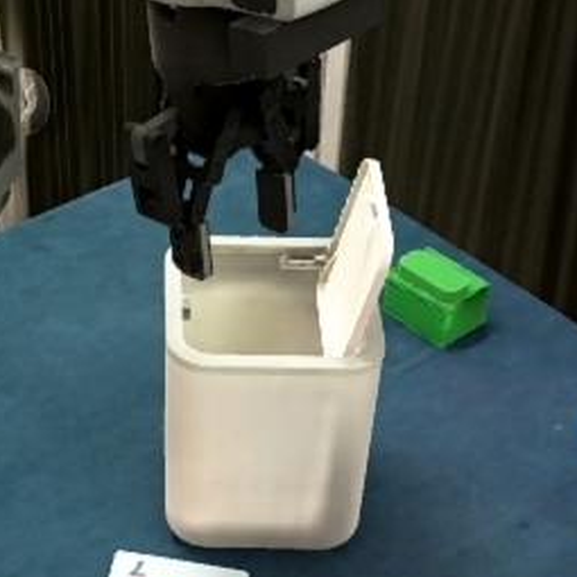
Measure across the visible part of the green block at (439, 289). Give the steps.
True size: about 6.4 cm
Edge pixels: (416, 330), (456, 262)
Apparent size = sqrt((456 - 416)^2 + (330 - 262)^2) = 79 px
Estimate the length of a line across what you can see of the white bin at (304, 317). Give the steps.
True size: about 13.7 cm
Edge pixels: (165, 354), (384, 354)
Apparent size = 384 - 165 = 219 px
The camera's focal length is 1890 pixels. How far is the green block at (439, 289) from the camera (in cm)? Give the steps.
Distance = focal length * true size / apparent size = 1890 * 6.4 / 79 = 153.1 cm
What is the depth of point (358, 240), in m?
1.232
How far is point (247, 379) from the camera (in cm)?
118.9
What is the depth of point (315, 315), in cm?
132.8
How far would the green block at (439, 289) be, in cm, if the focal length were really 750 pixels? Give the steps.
Distance = focal length * true size / apparent size = 750 * 6.4 / 79 = 60.8 cm
